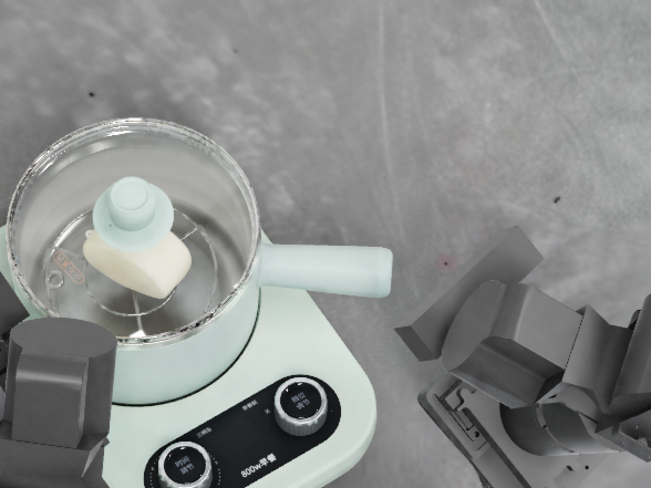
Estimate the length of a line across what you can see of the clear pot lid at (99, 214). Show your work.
True size: about 15.6 cm
Endpoints: (17, 184), (250, 271)
Size in pixels = sqrt((250 - 17)^2 + (271 - 184)^2) = 249 px
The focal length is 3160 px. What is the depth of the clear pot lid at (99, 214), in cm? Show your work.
Distance from the camera = focal length * true size / size in pixels = 3160 * 15.6 / 249 = 198.0 cm
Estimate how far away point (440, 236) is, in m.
2.11
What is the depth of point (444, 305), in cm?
179.5
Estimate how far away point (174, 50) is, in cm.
217.5
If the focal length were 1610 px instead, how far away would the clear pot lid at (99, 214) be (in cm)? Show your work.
Distance from the camera = focal length * true size / size in pixels = 1610 * 15.6 / 249 = 100.9 cm
